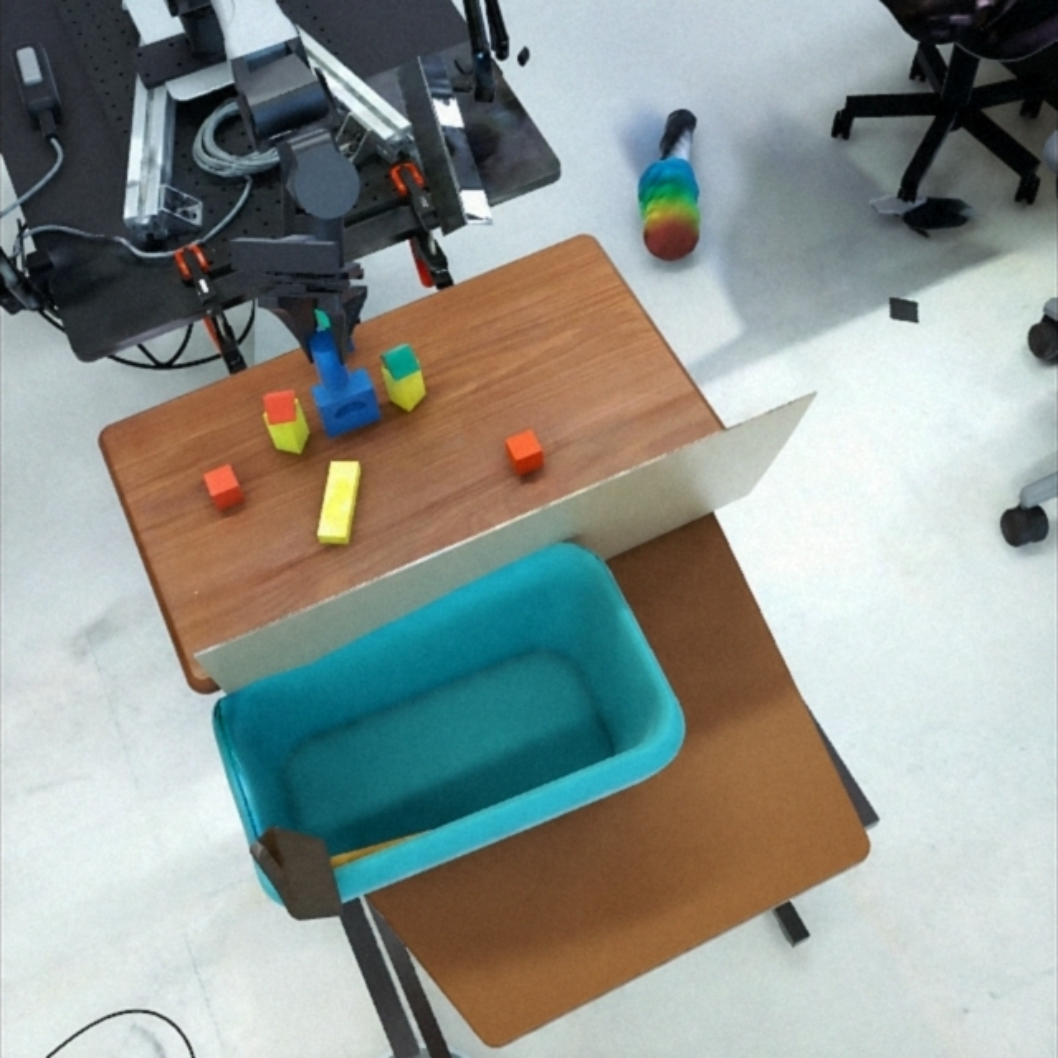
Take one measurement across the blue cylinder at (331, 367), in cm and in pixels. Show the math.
Real span ~ 6.5 cm
Edge pixels: (319, 330), (339, 389)
Span in the image = sqrt((339 - 319)**2 + (389 - 330)**2) = 62 px
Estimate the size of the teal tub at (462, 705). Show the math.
Real span ~ 40.7 cm
Edge pixels: (243, 826), (646, 639)
Span in the image = sqrt((646 - 243)**2 + (826 - 639)**2) = 444 px
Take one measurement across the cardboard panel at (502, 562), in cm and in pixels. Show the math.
Real span ~ 59.8 cm
Edge pixels: (218, 684), (786, 442)
Span in the image = sqrt((786 - 218)**2 + (684 - 442)**2) = 617 px
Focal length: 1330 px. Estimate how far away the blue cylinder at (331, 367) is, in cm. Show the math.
Distance from the camera = focal length * real span / span in the image = 1330 * 6.5 / 62 = 139.4 cm
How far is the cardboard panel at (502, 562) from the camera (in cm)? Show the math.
Distance from the camera = focal length * real span / span in the image = 1330 * 59.8 / 617 = 128.9 cm
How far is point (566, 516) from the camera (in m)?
1.224
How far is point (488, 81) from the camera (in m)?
1.520
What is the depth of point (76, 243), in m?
1.559
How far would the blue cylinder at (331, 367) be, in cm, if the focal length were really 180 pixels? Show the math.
Distance from the camera = focal length * real span / span in the image = 180 * 6.5 / 62 = 18.9 cm
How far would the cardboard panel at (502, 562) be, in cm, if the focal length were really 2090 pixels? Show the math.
Distance from the camera = focal length * real span / span in the image = 2090 * 59.8 / 617 = 202.6 cm
